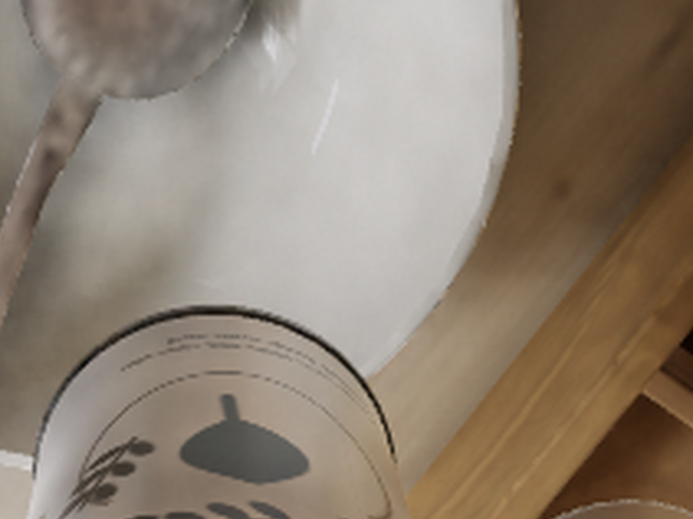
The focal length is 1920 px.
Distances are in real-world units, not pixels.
Measure the straight-line distance from pixel [487, 320] to pixel [582, 389].
Answer: approx. 1.9 in
For this image, is the camera closer to pixel [323, 11] or not, when compared with pixel [182, 415]? Answer yes or no.
Answer: no
Give the depth of pixel [582, 389] relative to the camera.
Answer: approx. 13.3 in
From the camera, how far is pixel [678, 408]?
Answer: approx. 13.2 in
What's the distance to pixel [464, 303] from the camera position?
Answer: approx. 15.1 in
What's the depth to pixel [60, 422]?
Answer: approx. 9.7 in
How far back from the lens is pixel [487, 320]?
Answer: approx. 15.1 in
